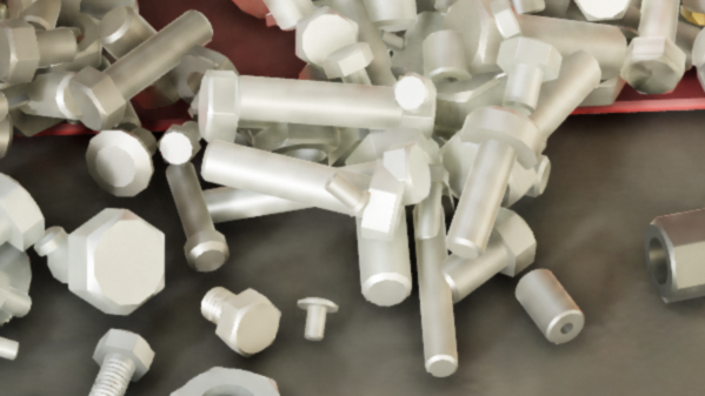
Q1. how far away is the hex bolt at (127, 357) from the camera in this shot
(in cm) Use a full sentence.
A1. The hex bolt at (127, 357) has a depth from the camera of 47.9 centimeters.

Q2. If you measured straight from the metal cylinder at (541, 290) to the point at (607, 256) with a ruler, what would you get, in cm? Use a full sentence.
A2. Taking depth into account, the metal cylinder at (541, 290) and the point at (607, 256) are 2.1 centimeters apart.

Q3. please estimate depth for the metal cylinder at (541, 290)
(in cm) Use a full sentence.
A3. In this image, the depth of the metal cylinder at (541, 290) is roughly 49.2 centimeters.

Q4. What is the direct line distance between the hex bolt at (127, 357) and the hex nut at (214, 388), in cm? Use a full sentence.
A4. The hex bolt at (127, 357) and the hex nut at (214, 388) sit about 1.5 centimeters from each other.

Q5. Measure the straight-line distance from the point at (371, 212) to the point at (426, 201). (in cm) Use a full sentence.
A5. The real-world distance between the point at (371, 212) and the point at (426, 201) is approximately 1.5 centimeters.

Q6. How far away from the viewer does the hex nut at (214, 388) sit, in cm? Use a full sentence.
A6. The z-distance from the camera to the hex nut at (214, 388) is 47.6 centimeters.

Q7. distance from camera to the point at (607, 256), in cm? Tell me briefly.
A7. The point at (607, 256) is at a depth of 50.9 centimeters.

Q8. In this picture, how far from the camera is the point at (371, 212), in cm? Use a full sentence.
A8. Measured from the camera, the point at (371, 212) is 49.0 centimeters away.

